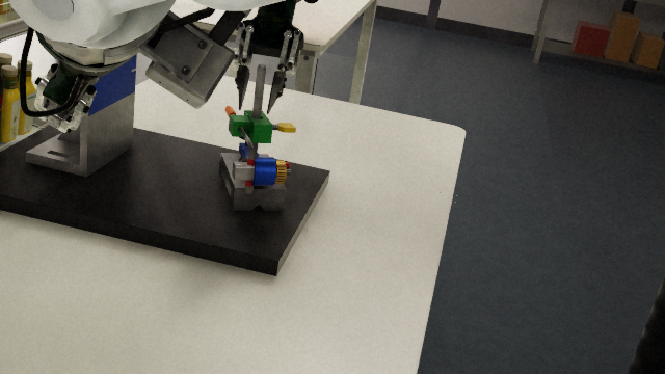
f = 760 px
Prompt: Tell me the distance between the camera and the rocker at pixel 268,169. Give it in centimeters. Reply in plain English.
Response: It's about 88.0 cm away.

Prompt: How far back from the lens is the long grey rod at pixel 261,80, in centimeters? Reply in plain English.
Response: Depth: 84.6 cm.

Prompt: Now find how far the long grey rod at pixel 261,80 is from the green block at pixel 261,134. Give it in centimeters. Reply in plain English.
Response: Roughly 6.0 cm in a straight line.

Prompt: Okay, pixel 392,142 versus the green block at pixel 261,134: which one's closer to the camera? Reply in plain English.
Response: The green block at pixel 261,134 is nearer the lens.

Prompt: Determine whether pixel 158,219 is positioned farther from the camera than pixel 435,197.
Response: no

Prompt: Estimate the distance from the camera to pixel 7,234. Give it in centimeters. Reply in plain English.
Response: Estimated at 83.6 cm.

